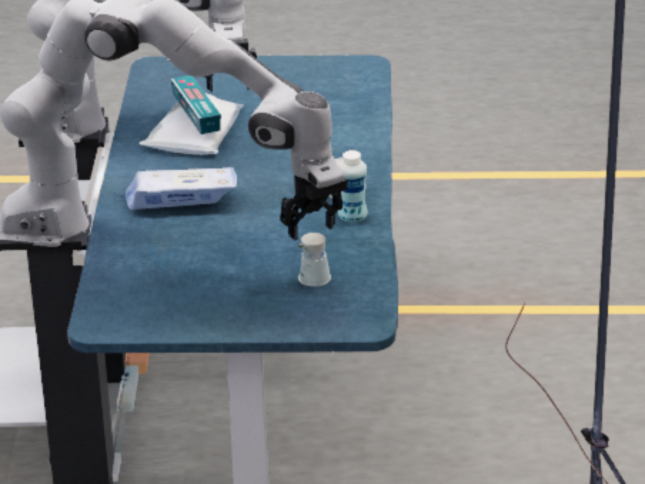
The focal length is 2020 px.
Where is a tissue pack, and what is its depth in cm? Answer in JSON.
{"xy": [151, 189], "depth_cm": 478.4}
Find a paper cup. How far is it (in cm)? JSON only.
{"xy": [310, 277], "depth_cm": 452.5}
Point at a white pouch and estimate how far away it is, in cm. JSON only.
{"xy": [176, 127], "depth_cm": 510.8}
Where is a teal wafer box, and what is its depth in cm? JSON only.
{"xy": [184, 87], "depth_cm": 516.4}
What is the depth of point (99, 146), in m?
5.140
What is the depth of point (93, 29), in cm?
429.2
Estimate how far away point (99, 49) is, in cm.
430.3
